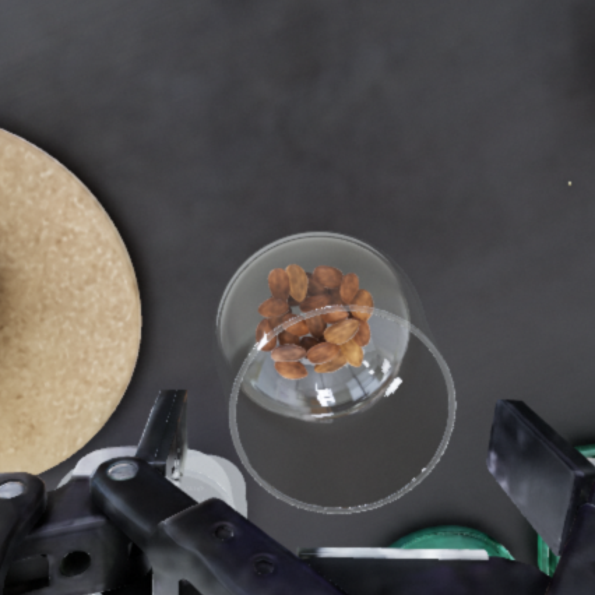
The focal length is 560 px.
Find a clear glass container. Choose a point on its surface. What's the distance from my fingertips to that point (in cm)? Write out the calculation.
Where the fingertips would meet: pixel (334, 405), depth ≈ 16.8 cm
Clear glass container: pixel (407, 377), depth ≈ 24.5 cm
Forward = object depth - fingertip depth = 24.5 - 16.8 = 7.7 cm
Right of the fingertips ≈ 4.0 cm
Down from the fingertips ≈ 0.5 cm
Straight-line distance = sqrt(forward^2 + right^2 + down^2) = sqrt(7.7^2 + 4.0^2 + 0.5^2) = 8.7 cm
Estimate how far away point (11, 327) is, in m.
0.263
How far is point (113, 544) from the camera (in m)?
0.102
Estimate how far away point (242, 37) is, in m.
0.246
